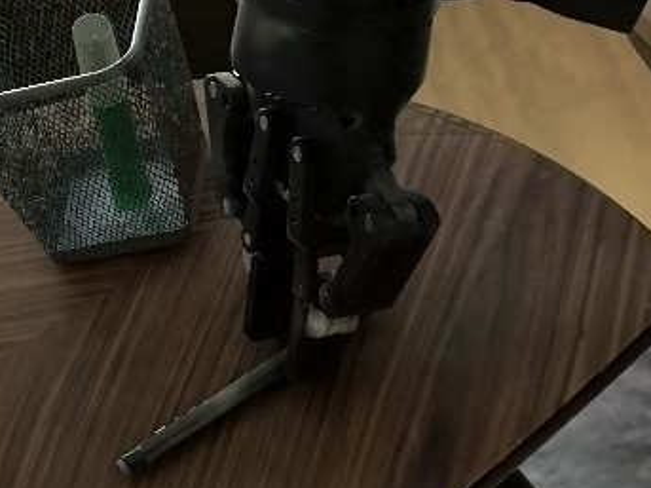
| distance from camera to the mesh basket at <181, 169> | 1040 mm |
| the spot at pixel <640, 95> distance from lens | 2474 mm |
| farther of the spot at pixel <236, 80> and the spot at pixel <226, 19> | The spot at pixel <226, 19> |
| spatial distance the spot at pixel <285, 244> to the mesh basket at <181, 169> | 89 mm |
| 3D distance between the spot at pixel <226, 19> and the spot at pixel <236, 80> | 1561 mm |
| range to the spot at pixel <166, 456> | 964 mm |
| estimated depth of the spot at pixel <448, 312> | 975 mm |
